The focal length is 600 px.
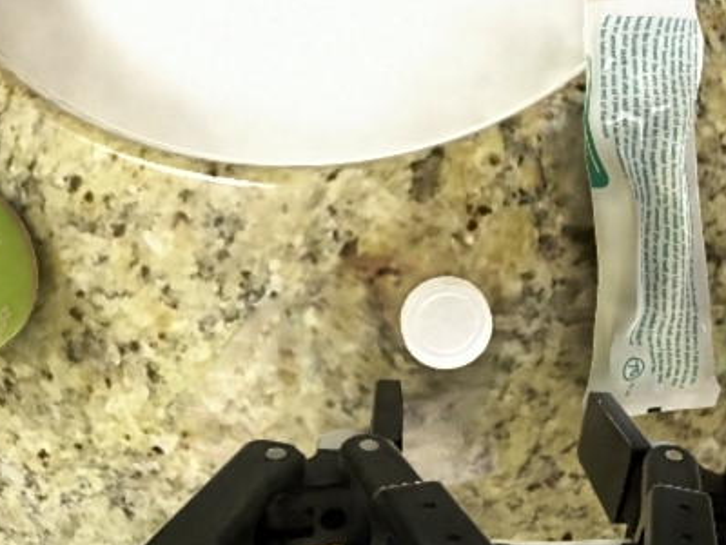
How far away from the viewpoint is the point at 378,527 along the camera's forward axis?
0.10 metres

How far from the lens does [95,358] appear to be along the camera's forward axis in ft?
0.71

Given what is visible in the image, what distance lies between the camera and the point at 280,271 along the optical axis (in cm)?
20.6

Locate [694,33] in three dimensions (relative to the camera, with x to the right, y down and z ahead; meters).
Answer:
(0.097, -0.073, 0.151)

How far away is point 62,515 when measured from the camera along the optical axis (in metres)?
0.24

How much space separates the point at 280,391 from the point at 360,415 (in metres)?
0.03

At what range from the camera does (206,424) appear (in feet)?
0.74

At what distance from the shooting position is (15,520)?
245 millimetres

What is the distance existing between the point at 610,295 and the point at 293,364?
0.375 feet

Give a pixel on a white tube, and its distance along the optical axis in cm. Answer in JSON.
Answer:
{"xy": [643, 293], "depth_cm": 17.5}

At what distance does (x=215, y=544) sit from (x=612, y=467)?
0.10 meters

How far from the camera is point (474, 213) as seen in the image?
0.652 feet

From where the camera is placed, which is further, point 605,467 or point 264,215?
point 264,215

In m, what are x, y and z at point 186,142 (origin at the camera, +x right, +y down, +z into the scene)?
(-0.078, -0.058, 0.254)

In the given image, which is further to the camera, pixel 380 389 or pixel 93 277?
pixel 93 277

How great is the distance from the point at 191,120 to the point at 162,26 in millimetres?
78

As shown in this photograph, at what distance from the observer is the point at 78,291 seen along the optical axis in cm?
20.8

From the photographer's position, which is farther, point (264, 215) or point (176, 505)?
point (176, 505)
